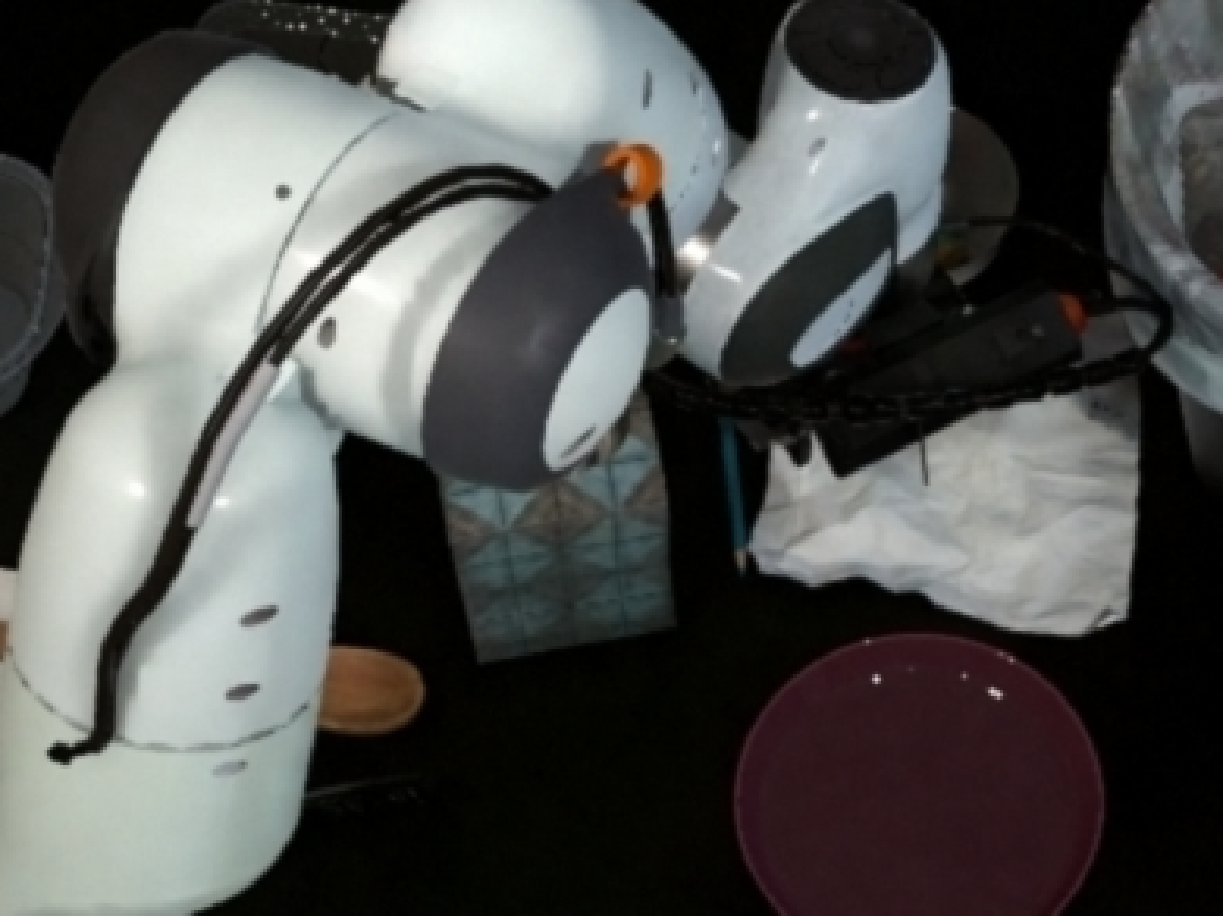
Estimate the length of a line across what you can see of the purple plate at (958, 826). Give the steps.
Real span ≈ 18.5 cm
Edge pixels: (736, 774), (1099, 774)
Span in the image = 1099 - 736 = 363 px
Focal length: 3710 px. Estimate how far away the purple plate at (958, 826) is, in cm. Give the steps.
Distance from the camera = focal length * real span / span in the image = 3710 * 18.5 / 363 = 189.1 cm
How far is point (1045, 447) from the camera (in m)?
2.025
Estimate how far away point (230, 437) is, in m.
1.179
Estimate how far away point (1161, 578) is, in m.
1.981
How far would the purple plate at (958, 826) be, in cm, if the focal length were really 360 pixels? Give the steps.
Distance from the camera = focal length * real span / span in the image = 360 * 18.5 / 363 = 18.3 cm
